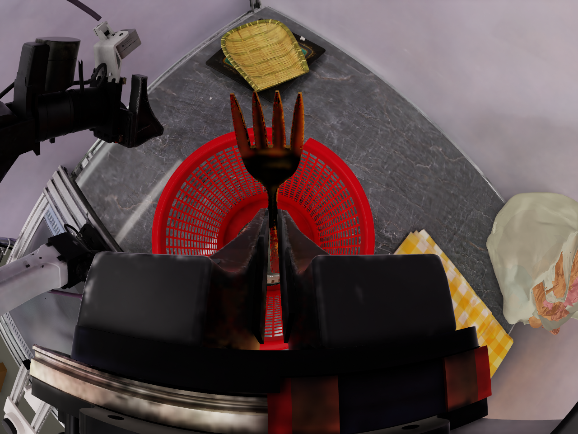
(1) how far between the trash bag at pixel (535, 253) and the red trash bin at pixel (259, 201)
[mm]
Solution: ~564 mm
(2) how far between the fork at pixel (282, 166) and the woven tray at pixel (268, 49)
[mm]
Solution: ~583 mm
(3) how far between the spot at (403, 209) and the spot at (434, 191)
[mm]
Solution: ~95 mm
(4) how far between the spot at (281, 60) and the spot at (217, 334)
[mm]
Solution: ~632 mm
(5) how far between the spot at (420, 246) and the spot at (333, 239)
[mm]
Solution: ~234 mm
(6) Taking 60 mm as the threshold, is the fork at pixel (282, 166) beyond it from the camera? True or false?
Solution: true
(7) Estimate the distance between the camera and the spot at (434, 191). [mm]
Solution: ~527 mm
